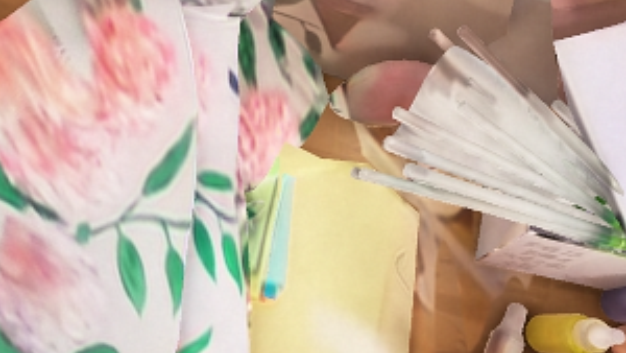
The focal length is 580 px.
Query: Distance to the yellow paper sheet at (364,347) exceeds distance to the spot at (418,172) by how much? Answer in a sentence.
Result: Along the optical axis, the yellow paper sheet at (364,347) is offset behind the spot at (418,172) by 11.9 centimetres.
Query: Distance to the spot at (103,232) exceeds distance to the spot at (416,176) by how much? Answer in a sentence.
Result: Along the optical axis, the spot at (103,232) is offset behind the spot at (416,176) by 6.3 centimetres.
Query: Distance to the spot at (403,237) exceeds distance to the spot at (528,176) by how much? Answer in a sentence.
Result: Along the optical axis, the spot at (403,237) is offset behind the spot at (528,176) by 10.6 centimetres.
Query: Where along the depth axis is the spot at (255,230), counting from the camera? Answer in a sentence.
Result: Relative to the camera, the spot at (255,230) sits at a depth of 48.1 centimetres.
